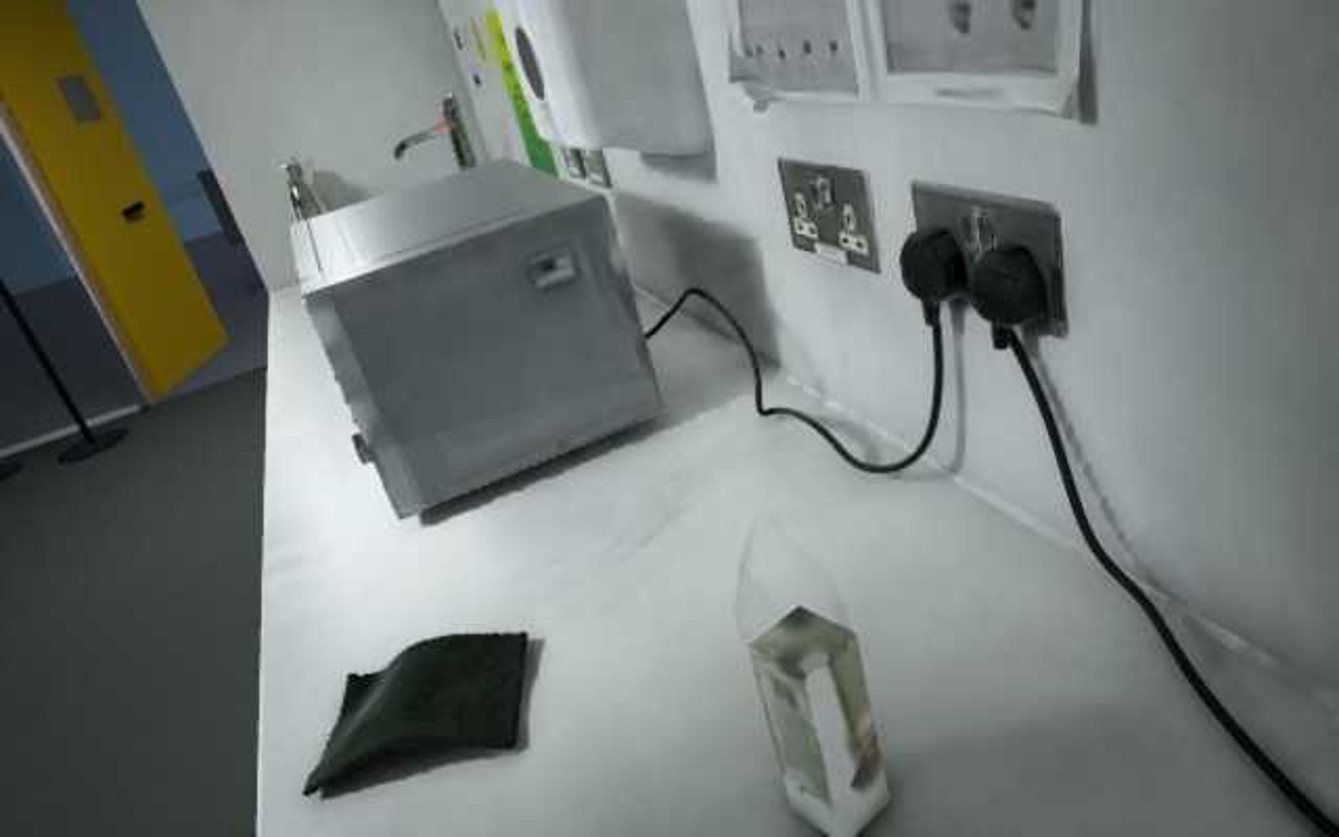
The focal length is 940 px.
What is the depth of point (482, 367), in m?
0.895
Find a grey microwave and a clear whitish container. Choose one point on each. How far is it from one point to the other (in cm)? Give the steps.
Grey microwave: at (528, 325), depth ≈ 89.9 cm
Clear whitish container: at (793, 658), depth ≈ 44.4 cm
Difference in the image plane ≈ 28.1 cm
Depth difference = 89.9 - 44.4 = 45.5 cm
Distance = √(difference in the image plane² + depth difference²) = √(28.1² + 45.5²) = 53.5 cm
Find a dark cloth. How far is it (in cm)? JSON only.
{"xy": [432, 685], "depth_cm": 66.1}
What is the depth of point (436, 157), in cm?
216.0
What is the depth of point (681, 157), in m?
1.076
